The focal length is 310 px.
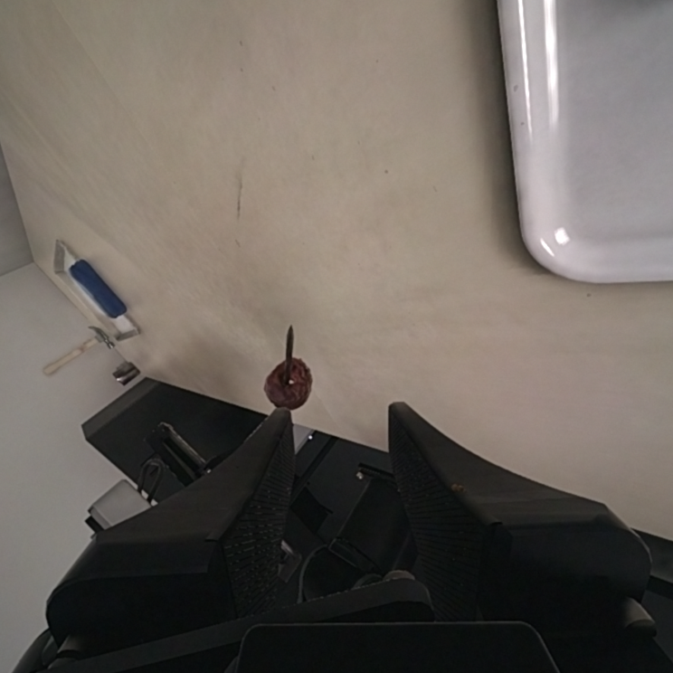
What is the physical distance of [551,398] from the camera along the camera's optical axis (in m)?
0.215

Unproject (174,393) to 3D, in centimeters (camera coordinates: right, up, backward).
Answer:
(-76.6, -26.3, -146.4)

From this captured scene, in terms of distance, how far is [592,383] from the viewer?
19.1 centimetres

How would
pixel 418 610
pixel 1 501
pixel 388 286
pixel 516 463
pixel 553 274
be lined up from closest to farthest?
1. pixel 418 610
2. pixel 553 274
3. pixel 388 286
4. pixel 516 463
5. pixel 1 501

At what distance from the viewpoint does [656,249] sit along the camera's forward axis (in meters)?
0.130

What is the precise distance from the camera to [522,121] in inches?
4.93

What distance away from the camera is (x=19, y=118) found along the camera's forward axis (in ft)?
1.526

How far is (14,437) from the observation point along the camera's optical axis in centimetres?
134.7

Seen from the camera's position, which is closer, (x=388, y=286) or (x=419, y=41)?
(x=419, y=41)

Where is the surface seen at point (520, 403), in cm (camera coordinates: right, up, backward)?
(13.6, -4.9, -23.3)

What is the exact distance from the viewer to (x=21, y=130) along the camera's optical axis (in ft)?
1.610

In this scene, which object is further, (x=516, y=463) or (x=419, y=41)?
(x=516, y=463)

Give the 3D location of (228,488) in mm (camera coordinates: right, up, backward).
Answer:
(-23, -32, -66)

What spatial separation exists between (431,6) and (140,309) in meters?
0.813

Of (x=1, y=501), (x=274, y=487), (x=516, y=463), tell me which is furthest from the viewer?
(x=1, y=501)

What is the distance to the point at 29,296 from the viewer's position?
1389 millimetres

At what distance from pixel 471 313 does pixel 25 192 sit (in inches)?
39.89

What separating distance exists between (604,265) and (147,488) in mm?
1718

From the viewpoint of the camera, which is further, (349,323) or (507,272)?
(349,323)

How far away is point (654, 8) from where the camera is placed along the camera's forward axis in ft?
0.320

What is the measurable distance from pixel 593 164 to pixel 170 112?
0.997 ft

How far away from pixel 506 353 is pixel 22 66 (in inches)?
23.95

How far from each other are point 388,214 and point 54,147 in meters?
0.555
